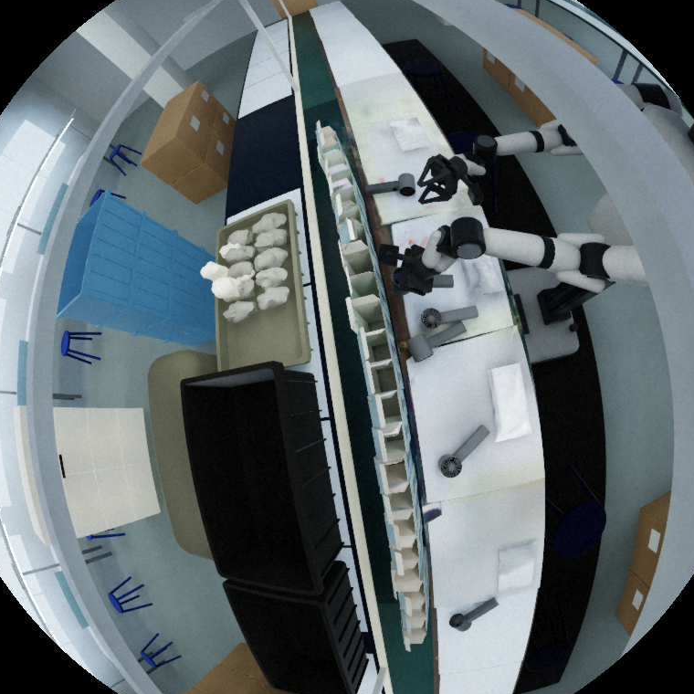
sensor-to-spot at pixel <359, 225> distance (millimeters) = 681
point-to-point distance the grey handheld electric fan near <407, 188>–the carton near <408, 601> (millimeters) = 1133
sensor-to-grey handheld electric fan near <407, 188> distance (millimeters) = 798
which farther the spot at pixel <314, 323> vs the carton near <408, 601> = spot at pixel <314, 323>
